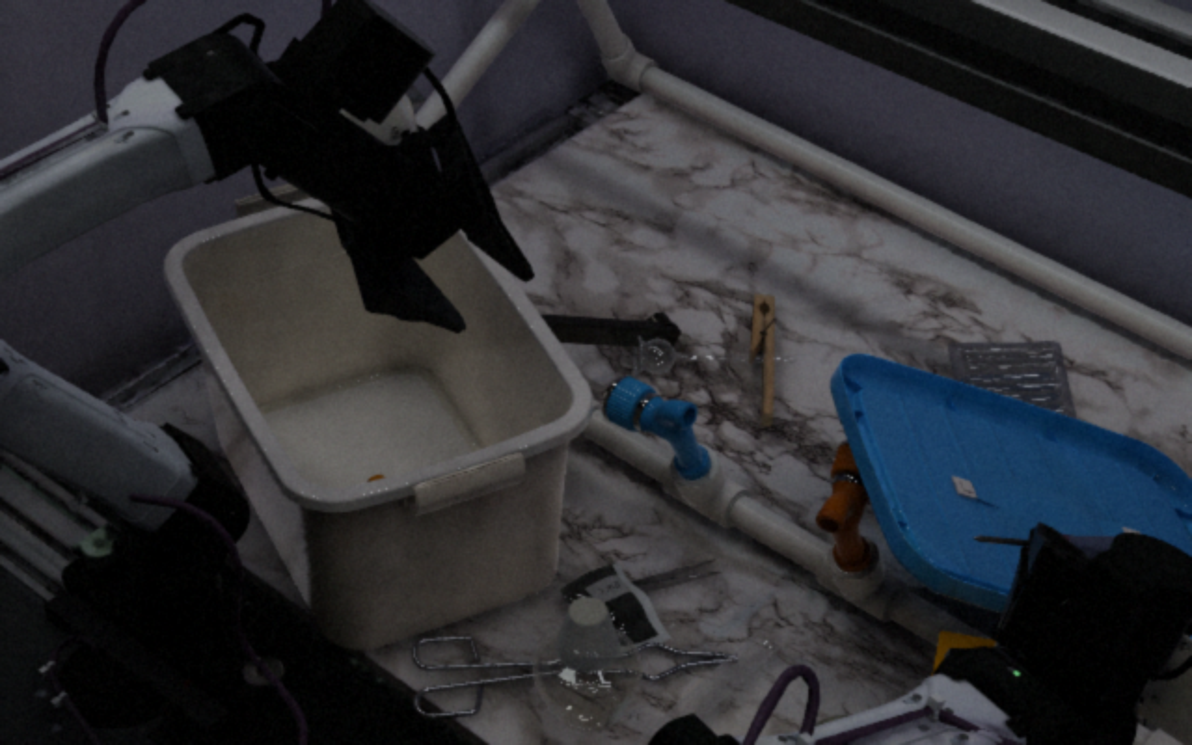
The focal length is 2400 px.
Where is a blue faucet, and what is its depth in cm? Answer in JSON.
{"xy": [663, 419], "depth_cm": 176.4}
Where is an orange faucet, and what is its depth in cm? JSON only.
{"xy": [850, 498], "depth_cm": 169.4}
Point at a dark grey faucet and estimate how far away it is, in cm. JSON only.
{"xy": [649, 332], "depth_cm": 199.1}
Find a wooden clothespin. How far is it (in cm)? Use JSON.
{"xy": [762, 306], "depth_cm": 205.2}
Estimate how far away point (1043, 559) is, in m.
1.448
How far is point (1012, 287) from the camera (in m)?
2.092
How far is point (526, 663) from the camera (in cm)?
174.5
